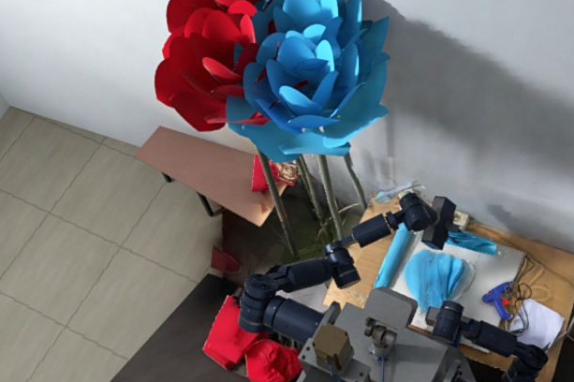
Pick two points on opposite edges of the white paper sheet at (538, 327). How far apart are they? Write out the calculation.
Actual size ≈ 12.3 cm
Edges: (521, 318), (556, 336)
Size in the image = √((556 − 521)² + (336 − 318)²) = 39 px
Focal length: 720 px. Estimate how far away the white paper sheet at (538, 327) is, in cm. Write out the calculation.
Depth = focal length × actual size ÷ size in the image = 720 × 12.3 ÷ 39 = 227.1 cm
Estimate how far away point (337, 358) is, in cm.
134.9
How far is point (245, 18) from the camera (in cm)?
183.4
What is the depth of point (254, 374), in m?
2.601
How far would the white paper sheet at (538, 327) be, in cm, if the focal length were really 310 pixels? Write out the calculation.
Depth = focal length × actual size ÷ size in the image = 310 × 12.3 ÷ 39 = 97.8 cm
